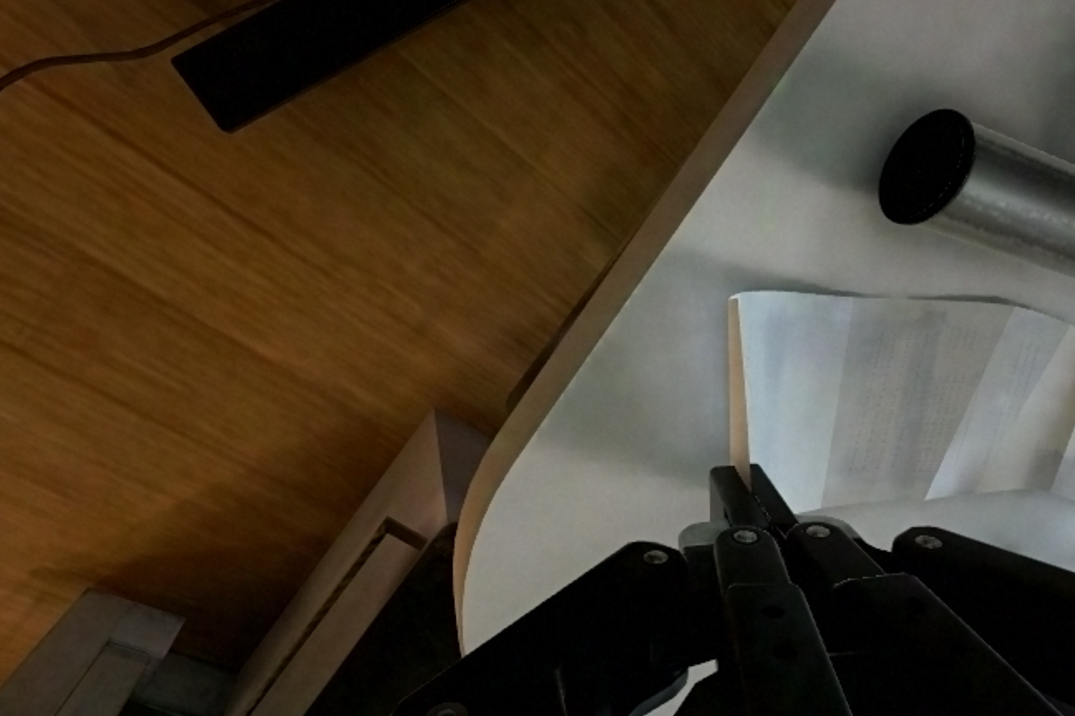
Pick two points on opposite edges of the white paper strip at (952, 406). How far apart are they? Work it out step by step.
Physical span ≈ 7.6 cm
Endpoints: (949, 495), (957, 302)
Apparent span = √((957 - 949)² + (495 - 302)²) = 193 px
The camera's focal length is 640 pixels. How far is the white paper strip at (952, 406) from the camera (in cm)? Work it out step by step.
Distance = focal length × physical span / apparent span = 640 × 7.6 / 193 = 25.2 cm
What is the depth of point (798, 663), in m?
0.081
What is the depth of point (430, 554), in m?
0.444
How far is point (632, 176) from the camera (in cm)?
90.0
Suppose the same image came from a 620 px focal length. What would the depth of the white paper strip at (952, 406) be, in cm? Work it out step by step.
Distance = focal length × physical span / apparent span = 620 × 7.6 / 193 = 24.4 cm
